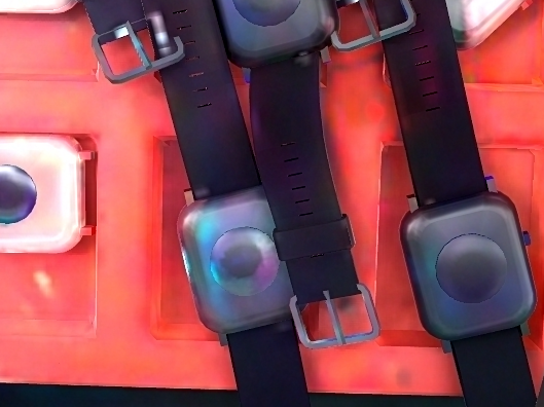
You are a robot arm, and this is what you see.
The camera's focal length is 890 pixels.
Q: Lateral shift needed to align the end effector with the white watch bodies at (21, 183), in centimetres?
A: 6.8 centimetres to the left
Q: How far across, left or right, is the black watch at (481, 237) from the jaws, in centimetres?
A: 7.5 centimetres to the right
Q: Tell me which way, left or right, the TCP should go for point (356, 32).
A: right
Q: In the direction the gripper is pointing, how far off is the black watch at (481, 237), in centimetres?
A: 12.5 centimetres
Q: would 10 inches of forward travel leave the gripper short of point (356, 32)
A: nope
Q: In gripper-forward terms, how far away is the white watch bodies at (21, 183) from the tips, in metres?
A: 0.143 metres
